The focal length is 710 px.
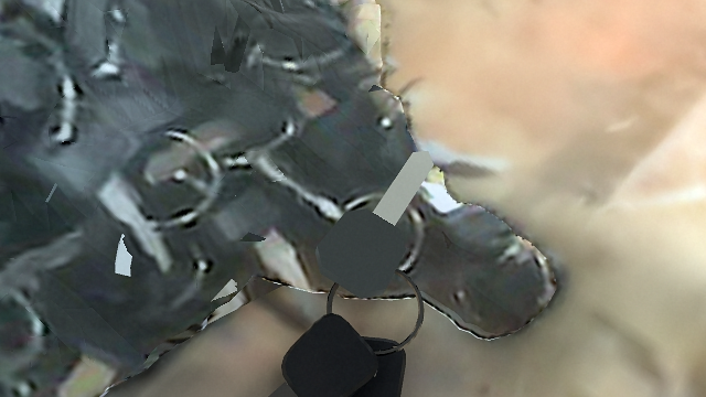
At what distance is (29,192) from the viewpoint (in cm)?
15.6

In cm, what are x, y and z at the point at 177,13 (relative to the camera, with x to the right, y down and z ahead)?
(-4.2, -4.4, 17.0)

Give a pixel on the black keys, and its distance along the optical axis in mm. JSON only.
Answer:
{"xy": [349, 357], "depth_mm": 165}

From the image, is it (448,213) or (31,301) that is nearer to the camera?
(31,301)

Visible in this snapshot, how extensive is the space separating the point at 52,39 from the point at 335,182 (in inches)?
3.02

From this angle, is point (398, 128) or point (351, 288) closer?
point (351, 288)

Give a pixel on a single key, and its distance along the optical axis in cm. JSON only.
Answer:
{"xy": [374, 235], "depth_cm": 18.0}

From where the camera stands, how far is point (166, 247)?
0.171 meters

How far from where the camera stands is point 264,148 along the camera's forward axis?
180 mm

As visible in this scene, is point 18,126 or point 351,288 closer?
point 18,126

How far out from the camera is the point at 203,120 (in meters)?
0.182

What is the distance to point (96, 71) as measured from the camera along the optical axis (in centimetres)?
16.3

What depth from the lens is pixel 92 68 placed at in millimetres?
162

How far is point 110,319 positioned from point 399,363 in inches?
2.63

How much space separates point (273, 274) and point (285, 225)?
0.013m

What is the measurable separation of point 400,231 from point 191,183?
0.054 metres

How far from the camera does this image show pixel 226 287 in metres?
0.176

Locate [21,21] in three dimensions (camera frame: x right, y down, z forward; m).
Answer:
(-0.075, -0.040, 0.162)

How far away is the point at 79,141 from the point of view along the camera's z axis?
0.531ft
